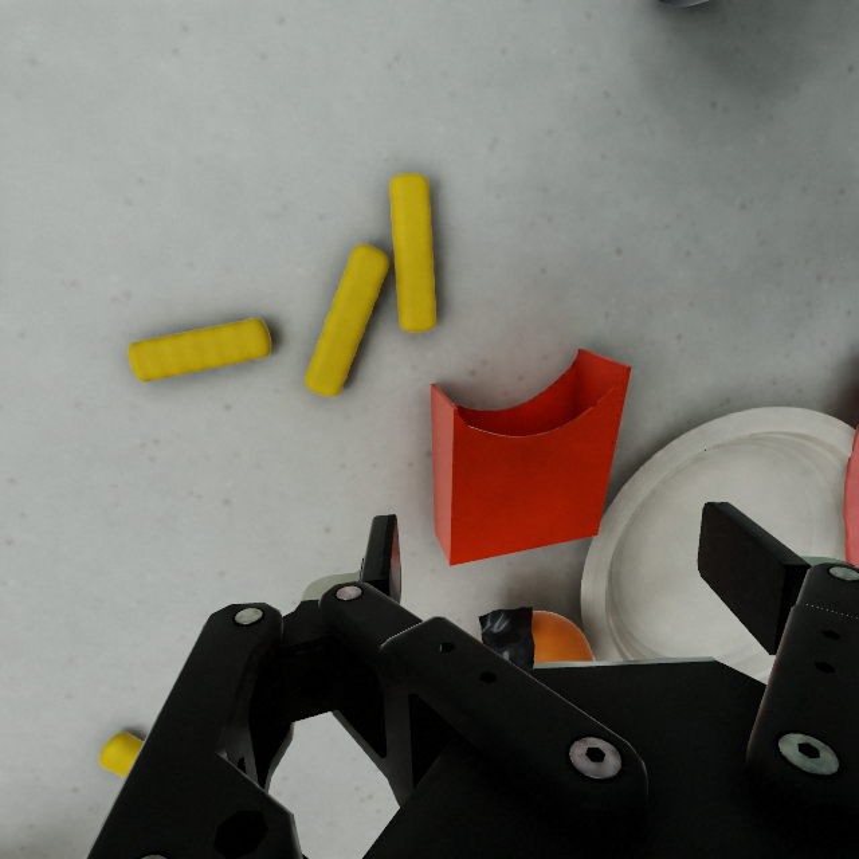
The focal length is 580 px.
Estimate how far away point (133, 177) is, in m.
0.184
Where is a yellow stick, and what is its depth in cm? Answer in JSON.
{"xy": [152, 359], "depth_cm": 19.0}
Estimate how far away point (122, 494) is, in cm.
20.9
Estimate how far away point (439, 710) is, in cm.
8.3
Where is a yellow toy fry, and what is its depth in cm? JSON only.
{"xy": [420, 297], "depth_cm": 20.4}
